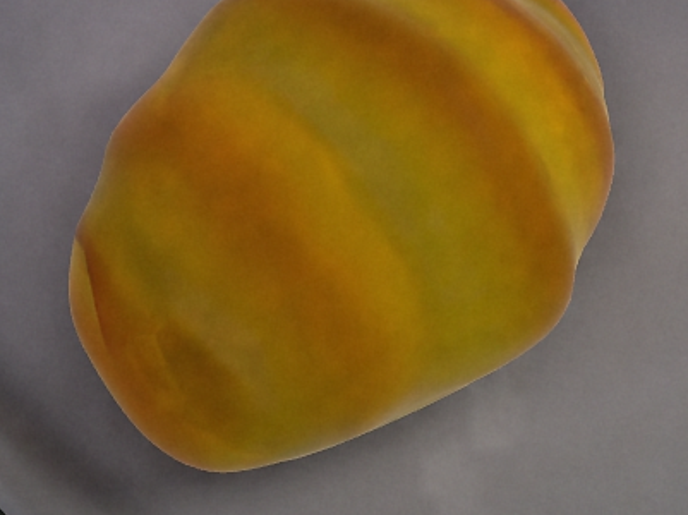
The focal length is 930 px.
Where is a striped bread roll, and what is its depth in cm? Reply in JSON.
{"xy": [338, 172], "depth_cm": 11.4}
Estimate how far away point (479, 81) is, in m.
0.119
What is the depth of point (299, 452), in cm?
12.9
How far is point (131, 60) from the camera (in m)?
0.176
